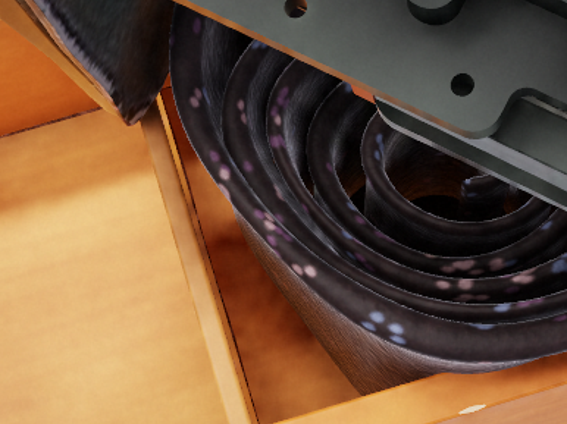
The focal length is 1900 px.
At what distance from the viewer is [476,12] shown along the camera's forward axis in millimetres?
200

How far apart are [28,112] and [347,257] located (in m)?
0.089

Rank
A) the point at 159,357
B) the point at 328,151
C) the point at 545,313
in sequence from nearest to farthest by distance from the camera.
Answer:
the point at 545,313 → the point at 328,151 → the point at 159,357

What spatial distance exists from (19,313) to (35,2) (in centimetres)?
10.1

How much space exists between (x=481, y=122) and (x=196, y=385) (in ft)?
0.480

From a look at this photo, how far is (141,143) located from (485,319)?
103mm

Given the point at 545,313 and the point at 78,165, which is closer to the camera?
the point at 545,313

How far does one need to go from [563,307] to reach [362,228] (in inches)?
1.42

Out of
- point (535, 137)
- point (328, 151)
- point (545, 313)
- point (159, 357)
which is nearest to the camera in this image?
point (535, 137)

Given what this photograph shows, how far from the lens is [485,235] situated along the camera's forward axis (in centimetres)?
28.9

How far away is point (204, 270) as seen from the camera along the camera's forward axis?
29.7 cm

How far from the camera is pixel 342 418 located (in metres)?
0.285

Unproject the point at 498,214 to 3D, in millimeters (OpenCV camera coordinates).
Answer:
(36, 0, 317)

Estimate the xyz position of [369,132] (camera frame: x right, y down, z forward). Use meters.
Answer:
(0.013, -0.012, 0.298)

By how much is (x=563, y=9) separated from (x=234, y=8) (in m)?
0.035

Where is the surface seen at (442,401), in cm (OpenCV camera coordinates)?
(2.4, 2.8, 28.4)

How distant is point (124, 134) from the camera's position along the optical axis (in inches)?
13.89

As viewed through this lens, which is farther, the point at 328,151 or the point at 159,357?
the point at 159,357

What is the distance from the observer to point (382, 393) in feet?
0.937

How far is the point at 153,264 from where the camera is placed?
343 mm

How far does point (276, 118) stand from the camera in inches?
11.39

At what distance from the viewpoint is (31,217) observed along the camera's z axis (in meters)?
0.348
